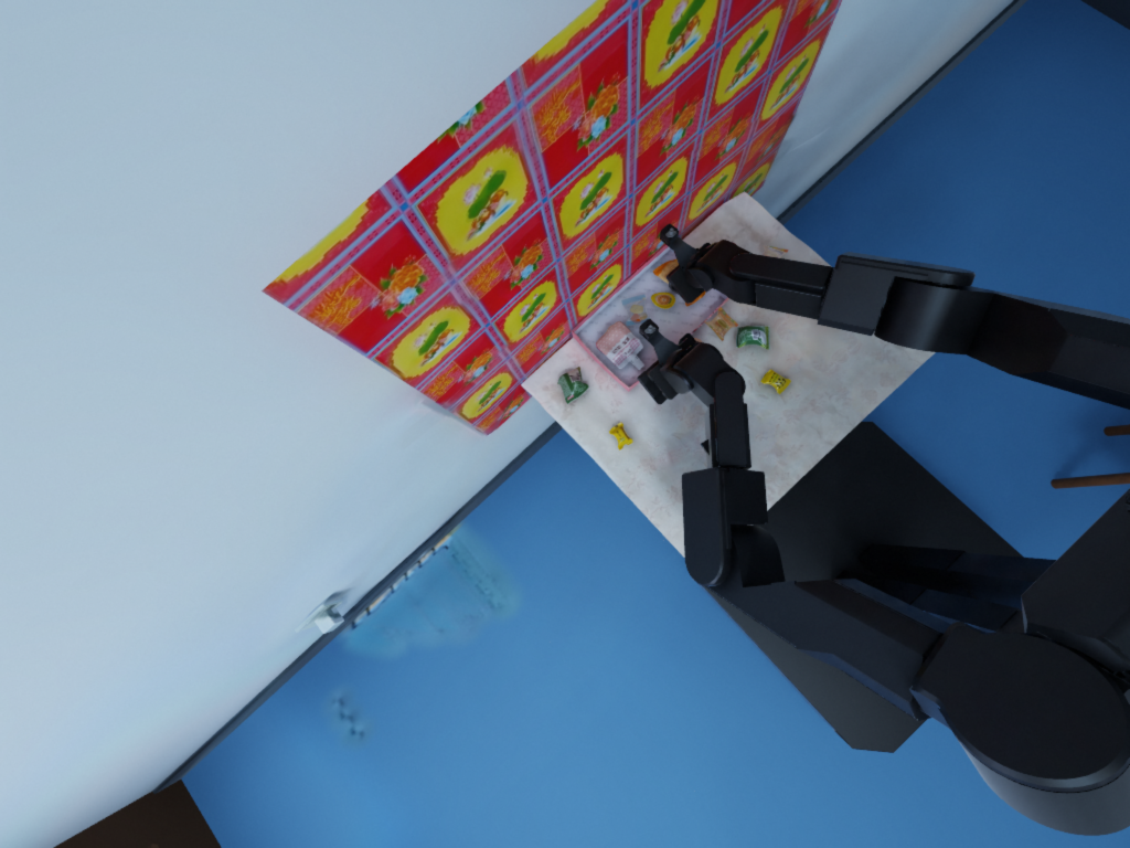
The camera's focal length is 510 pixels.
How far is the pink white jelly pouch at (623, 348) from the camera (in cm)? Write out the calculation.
Actual size ≈ 8.9 cm
Edge pixels: (605, 331), (637, 361)
Size in pixels = √((637 − 605)² + (361 − 331)²) = 44 px
Distance from the camera = focal length × actual size ÷ size in pixels = 510 × 8.9 ÷ 44 = 103.2 cm
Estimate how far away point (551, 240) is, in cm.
72.0
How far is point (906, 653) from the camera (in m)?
0.497
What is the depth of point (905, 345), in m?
0.709
